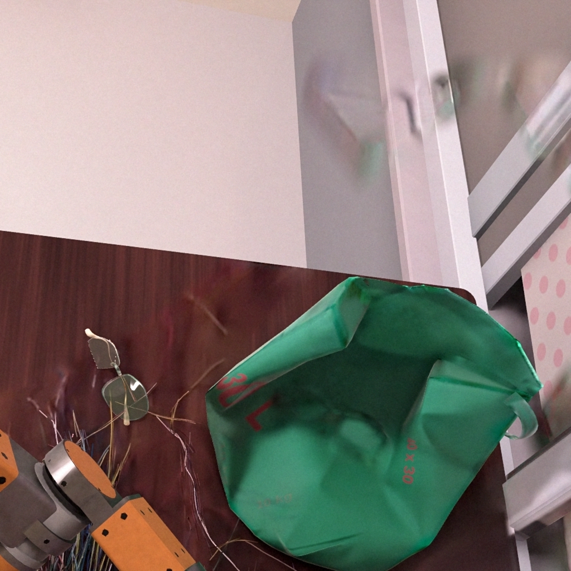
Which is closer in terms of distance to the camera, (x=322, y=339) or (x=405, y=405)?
(x=322, y=339)

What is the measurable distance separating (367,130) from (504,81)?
497 millimetres

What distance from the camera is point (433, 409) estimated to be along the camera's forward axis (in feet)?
3.617

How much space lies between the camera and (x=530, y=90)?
146.8 cm

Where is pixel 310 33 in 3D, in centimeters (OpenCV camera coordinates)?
(6.2, -63.1, 252.4)

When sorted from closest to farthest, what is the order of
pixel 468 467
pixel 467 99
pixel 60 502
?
pixel 60 502 → pixel 468 467 → pixel 467 99

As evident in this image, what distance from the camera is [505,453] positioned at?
138.2 cm

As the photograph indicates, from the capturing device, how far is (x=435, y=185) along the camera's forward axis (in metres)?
1.641

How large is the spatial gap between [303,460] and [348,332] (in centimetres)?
19.4

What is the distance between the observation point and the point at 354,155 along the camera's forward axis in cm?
207.8

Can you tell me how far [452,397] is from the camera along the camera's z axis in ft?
3.590

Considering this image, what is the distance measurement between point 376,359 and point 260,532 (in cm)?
24.1

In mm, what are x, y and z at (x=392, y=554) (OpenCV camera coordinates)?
(122, 307, 1149)

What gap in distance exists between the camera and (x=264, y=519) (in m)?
1.152

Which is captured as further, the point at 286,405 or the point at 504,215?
the point at 504,215

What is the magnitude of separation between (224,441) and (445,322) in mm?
292

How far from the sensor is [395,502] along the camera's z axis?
1.169m

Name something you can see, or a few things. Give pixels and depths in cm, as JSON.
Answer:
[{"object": "green bag", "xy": [377, 443], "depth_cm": 120.3}, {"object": "eyeglasses", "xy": [136, 407], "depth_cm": 120.3}]
